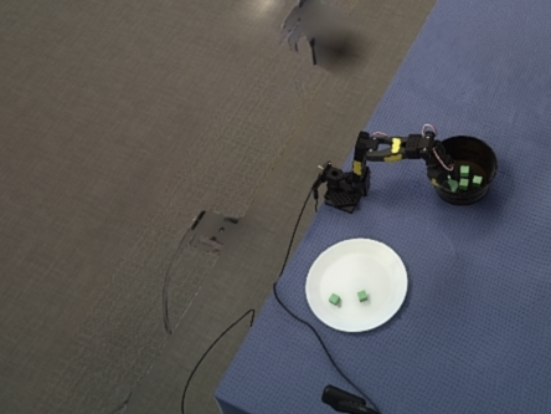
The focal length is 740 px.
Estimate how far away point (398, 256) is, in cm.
180.7
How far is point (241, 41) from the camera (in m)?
3.22
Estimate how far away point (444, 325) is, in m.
1.73
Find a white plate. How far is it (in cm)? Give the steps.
Position in the image: (384, 287)
Edges: (305, 285), (406, 285)
Apparent span = 406 - 305 = 101 px
Physical span ≈ 24.7 cm
Distance from the camera = focal length × physical span / apparent span = 740 × 24.7 / 101 = 181.0 cm
